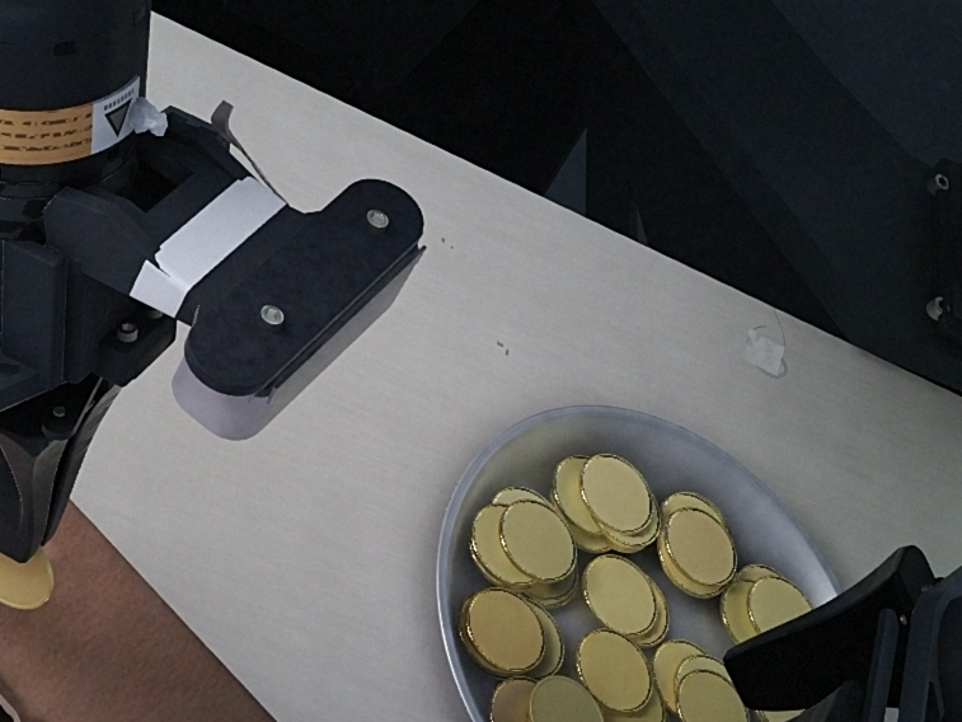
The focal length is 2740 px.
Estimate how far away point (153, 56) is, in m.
1.055
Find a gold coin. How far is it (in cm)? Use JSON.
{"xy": [625, 689], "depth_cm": 101.5}
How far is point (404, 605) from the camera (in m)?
0.993
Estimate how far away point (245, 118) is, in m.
1.065
